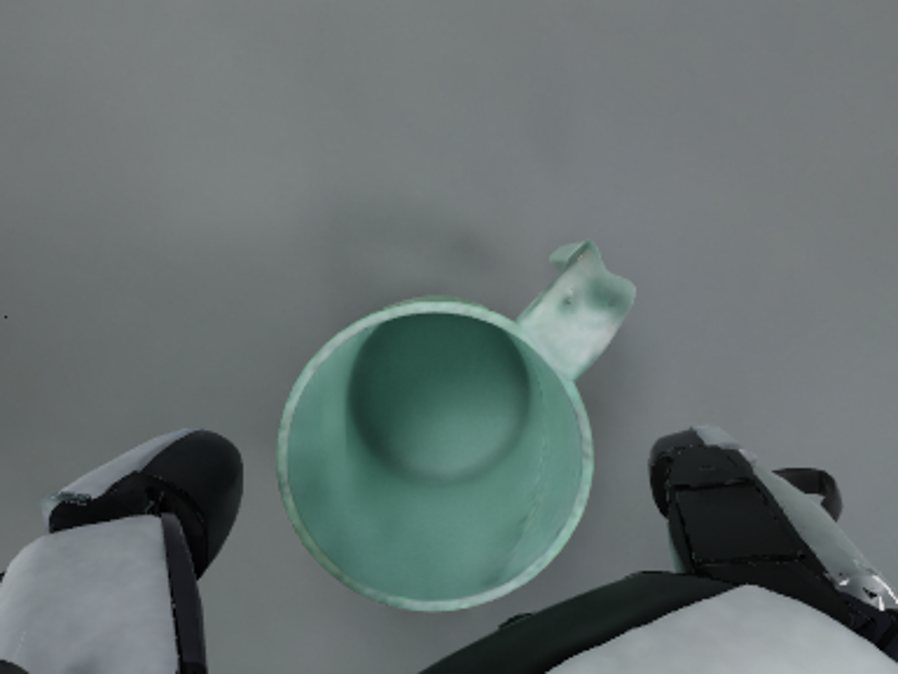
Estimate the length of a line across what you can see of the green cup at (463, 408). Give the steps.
Physical size ≈ 8.3 cm
Edges: (425, 296), (523, 583)
Size in pixels = sqrt((523 - 425)^2 + (583 - 296)^2) = 303 px
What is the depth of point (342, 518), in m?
0.209
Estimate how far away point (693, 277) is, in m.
0.278
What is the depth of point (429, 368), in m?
0.278
